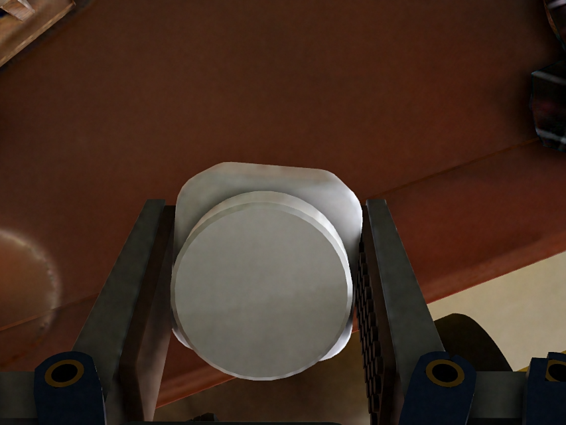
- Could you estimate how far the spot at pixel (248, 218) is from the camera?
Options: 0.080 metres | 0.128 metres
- 0.128 metres
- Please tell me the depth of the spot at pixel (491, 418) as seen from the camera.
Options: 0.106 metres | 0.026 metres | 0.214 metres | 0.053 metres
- 0.106 metres
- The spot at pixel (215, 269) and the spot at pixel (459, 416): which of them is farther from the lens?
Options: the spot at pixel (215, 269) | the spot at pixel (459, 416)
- the spot at pixel (215, 269)
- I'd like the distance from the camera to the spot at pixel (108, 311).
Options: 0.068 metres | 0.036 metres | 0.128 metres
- 0.128 metres
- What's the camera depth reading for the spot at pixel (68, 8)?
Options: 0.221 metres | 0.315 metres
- 0.221 metres
